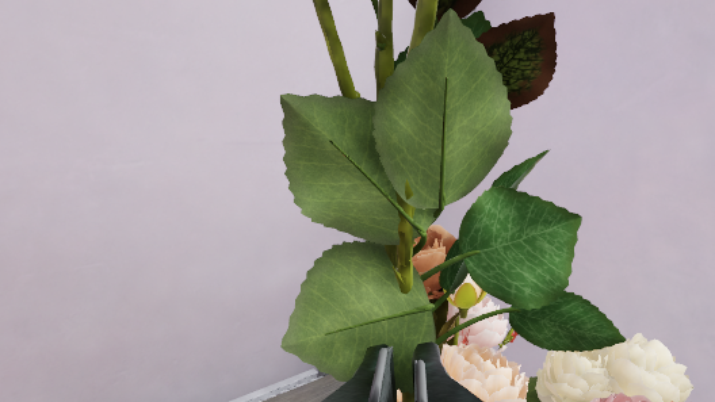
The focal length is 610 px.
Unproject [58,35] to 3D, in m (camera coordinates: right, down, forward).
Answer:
(-0.211, -0.115, 0.467)

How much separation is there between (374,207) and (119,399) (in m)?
0.641

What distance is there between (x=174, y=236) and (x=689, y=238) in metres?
0.515

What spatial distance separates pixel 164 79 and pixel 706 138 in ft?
1.643

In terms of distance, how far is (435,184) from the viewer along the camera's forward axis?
4.86 inches

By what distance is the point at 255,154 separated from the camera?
25.45 inches

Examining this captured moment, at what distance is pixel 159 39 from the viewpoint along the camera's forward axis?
520mm

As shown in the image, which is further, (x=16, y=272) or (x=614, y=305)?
(x=614, y=305)

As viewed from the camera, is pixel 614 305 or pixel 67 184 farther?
pixel 614 305

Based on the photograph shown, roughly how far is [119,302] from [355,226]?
1.781 feet

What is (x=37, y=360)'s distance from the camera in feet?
1.885

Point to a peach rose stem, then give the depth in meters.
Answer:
(381,163), 0.123 meters

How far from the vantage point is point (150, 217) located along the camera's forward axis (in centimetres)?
59.1

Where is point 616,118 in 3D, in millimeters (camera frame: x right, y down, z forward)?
(273, -85, 635)

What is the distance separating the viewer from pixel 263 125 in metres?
0.636

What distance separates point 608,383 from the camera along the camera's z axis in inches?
14.74

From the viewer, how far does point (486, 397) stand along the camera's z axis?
31.1 cm
